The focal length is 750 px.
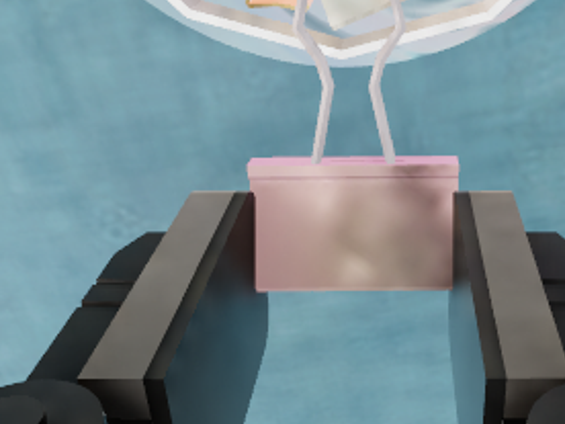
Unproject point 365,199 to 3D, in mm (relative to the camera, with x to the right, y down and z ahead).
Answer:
(10, -1, 90)

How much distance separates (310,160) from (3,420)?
0.049 metres

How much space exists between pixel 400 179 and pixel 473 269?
2.3cm

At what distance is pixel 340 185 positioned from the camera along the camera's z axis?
0.090 meters

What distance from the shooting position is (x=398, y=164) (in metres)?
0.088

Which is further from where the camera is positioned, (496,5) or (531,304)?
(496,5)

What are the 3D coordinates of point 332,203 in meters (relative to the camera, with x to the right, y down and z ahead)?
(0.006, -0.001, 0.090)

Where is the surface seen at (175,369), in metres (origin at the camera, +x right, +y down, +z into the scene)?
(-0.008, 0.013, 0.061)

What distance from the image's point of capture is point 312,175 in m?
0.090

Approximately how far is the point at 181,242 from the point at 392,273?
1.02 inches

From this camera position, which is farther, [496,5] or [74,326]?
[496,5]

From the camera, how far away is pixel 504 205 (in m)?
0.080

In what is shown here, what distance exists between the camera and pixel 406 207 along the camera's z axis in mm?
89

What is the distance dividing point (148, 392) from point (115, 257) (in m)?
0.028

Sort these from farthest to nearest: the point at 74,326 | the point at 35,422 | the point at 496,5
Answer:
the point at 496,5, the point at 74,326, the point at 35,422

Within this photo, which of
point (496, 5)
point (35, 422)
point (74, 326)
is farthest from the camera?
point (496, 5)

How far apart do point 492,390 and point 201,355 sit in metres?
0.027

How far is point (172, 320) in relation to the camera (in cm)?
6.6

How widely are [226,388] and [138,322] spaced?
0.051 ft

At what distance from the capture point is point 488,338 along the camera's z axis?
0.193ft

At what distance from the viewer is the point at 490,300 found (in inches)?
2.51

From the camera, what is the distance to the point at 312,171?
0.293 feet
